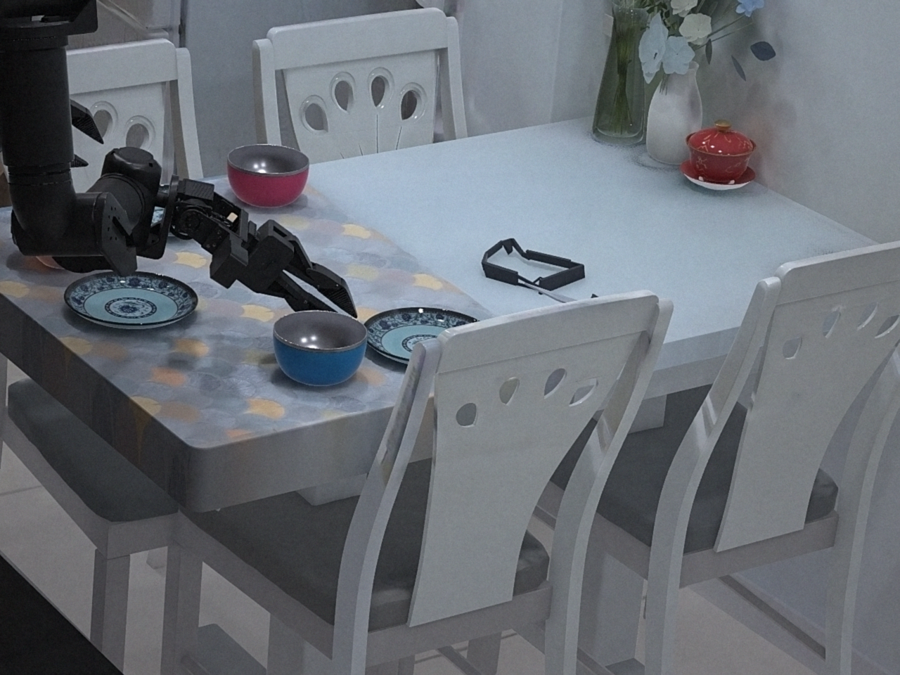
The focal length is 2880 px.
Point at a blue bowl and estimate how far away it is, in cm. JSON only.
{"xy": [333, 347], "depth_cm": 378.9}
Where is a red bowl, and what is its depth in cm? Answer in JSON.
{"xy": [246, 173], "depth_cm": 423.8}
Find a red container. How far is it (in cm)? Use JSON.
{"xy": [717, 137], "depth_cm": 446.2}
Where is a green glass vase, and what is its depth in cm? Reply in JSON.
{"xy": [628, 129], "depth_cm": 463.4}
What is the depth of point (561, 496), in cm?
428.7
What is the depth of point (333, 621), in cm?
385.6
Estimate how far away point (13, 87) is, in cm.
339.9
